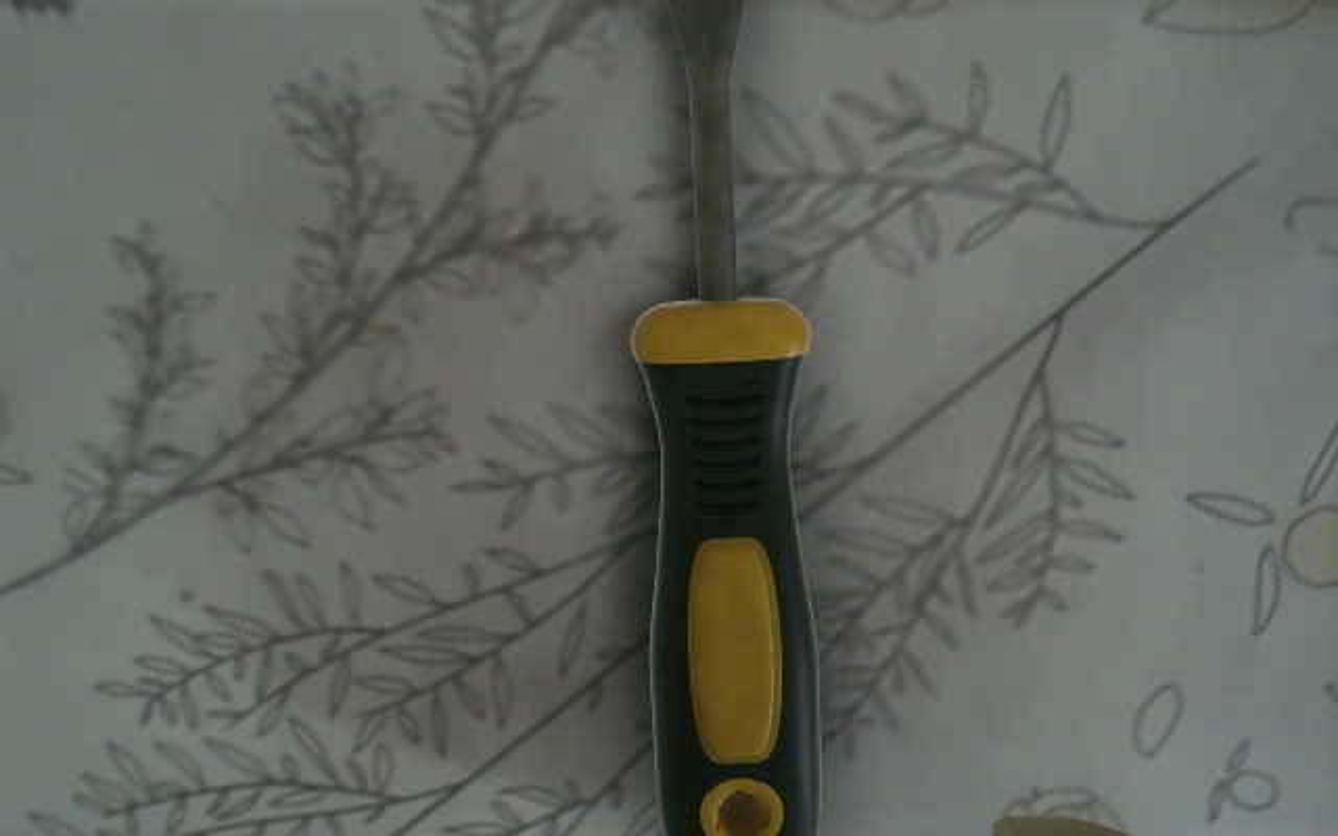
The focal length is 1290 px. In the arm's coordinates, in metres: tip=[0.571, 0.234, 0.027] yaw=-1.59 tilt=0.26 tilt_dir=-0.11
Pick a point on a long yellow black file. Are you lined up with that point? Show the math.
Long yellow black file: pixel (716, 500)
Where the gripper would land: (666, 704)
Error right in the image ≈ 0.005 m
Error up in the image ≈ 0.021 m
Image right, in the arm's axes = (cos(yaw), sin(yaw)) = (cos(-1.59), sin(-1.59)) = (-0.019, -1.000)
Image up, in the arm's axes = (-sin(yaw), cos(yaw)) = (1.000, -0.019)
Move = error right × image right + error up × image up = 0.005 × (-0.019, -1.000) + 0.021 × (1.000, -0.019) = (0.021, -0.005) m
New position = tip + move = (0.571, 0.234) + (0.021, -0.005) = (0.592, 0.229) m
Distance to move = √(0.021² + (-0.005)²) = 0.022 m
Lined up (within 0.02 m)? 0.022 ≥ 0.02, so no
